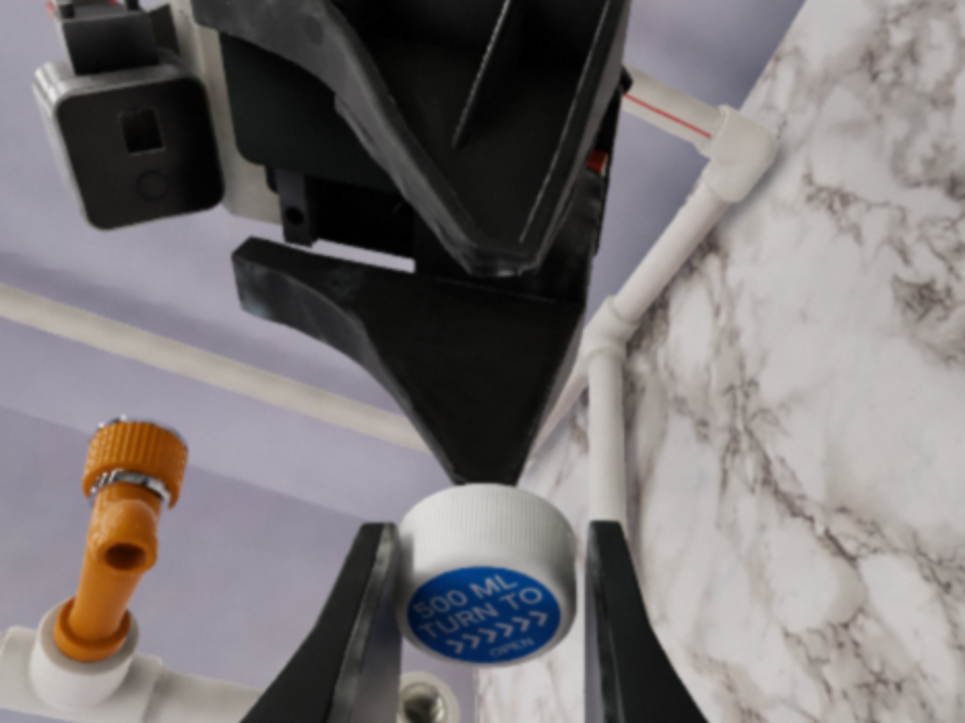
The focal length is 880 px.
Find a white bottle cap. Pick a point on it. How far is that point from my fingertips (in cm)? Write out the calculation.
Where the fingertips would meet: at (489, 586), depth ≈ 15.1 cm
White bottle cap: at (461, 562), depth ≈ 13.3 cm
Ahead = object depth - fingertip depth = 13.3 - 15.1 = -1.8 cm
Right of the fingertips ≈ -0.3 cm
Down from the fingertips ≈ -0.7 cm
Distance = √(ahead² + right² + down²) = √((-1.8)² + (-0.3)² + (-0.7)²) = 2.0 cm
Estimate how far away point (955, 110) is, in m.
0.44
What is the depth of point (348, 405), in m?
0.79
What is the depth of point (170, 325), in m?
0.81
